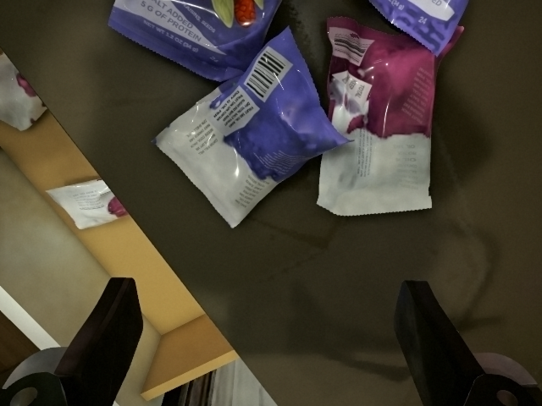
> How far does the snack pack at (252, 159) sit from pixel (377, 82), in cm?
Roughly 8.2 cm in a straight line.
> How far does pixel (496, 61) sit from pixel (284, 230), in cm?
Roughly 16.7 cm in a straight line.
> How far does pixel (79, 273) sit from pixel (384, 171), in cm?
Roughly 35.3 cm in a straight line.
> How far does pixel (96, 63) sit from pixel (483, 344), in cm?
Roughly 34.8 cm in a straight line.
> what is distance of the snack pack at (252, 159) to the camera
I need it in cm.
The snack pack at (252, 159) sits about 22.3 cm away.
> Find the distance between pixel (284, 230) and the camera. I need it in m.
I'd estimate 0.264 m.
